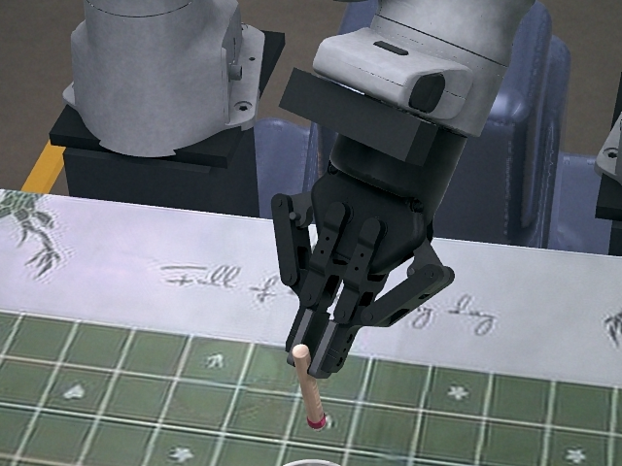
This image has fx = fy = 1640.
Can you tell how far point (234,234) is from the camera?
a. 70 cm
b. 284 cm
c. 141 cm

c

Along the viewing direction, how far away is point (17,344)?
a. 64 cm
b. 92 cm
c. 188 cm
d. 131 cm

d

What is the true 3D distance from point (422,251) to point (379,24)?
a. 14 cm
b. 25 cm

a

